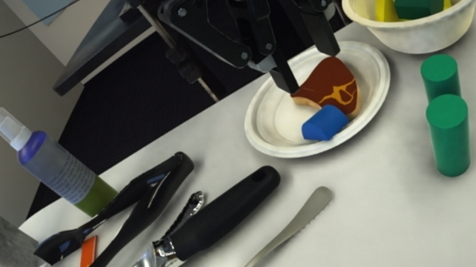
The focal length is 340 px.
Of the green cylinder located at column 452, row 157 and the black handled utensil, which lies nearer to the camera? Of the green cylinder located at column 452, row 157 and the black handled utensil, the camera is closer to the green cylinder.
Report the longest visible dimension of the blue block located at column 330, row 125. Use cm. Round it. Taking its longest dimension, the blue block located at column 330, row 125 measures about 4 centimeters.
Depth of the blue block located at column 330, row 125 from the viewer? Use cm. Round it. In camera coordinates, the blue block located at column 330, row 125 has a depth of 28 centimeters.
